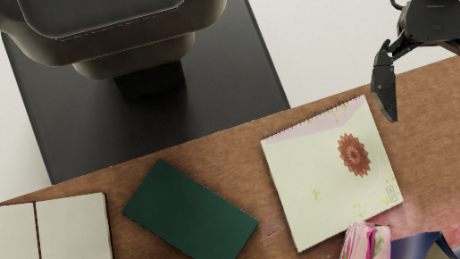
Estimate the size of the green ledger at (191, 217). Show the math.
Real size ≈ 19.7 cm
Opposite edges: (139, 184), (241, 250)
Size in the image = √((241 − 139)² + (250 − 184)²) = 121 px
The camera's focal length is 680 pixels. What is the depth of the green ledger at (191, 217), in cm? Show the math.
Depth = focal length × real size / size in the image = 680 × 19.7 / 121 = 110.7 cm
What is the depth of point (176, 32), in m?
0.84
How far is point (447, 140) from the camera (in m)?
1.21
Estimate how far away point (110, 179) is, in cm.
112.8
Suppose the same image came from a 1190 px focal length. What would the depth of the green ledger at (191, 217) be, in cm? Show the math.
Depth = focal length × real size / size in the image = 1190 × 19.7 / 121 = 193.7 cm
